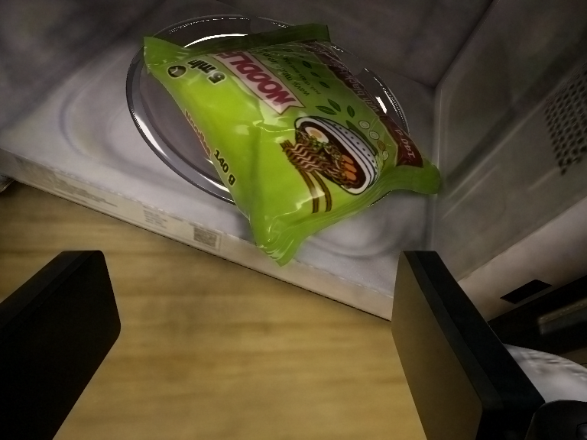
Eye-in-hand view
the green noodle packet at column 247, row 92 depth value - 21.9 cm.
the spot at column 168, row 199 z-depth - 22.2 cm.
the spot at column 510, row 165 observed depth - 18.4 cm.
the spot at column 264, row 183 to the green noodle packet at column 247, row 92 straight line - 6.2 cm.
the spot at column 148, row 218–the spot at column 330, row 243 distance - 12.1 cm.
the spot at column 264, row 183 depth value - 19.8 cm.
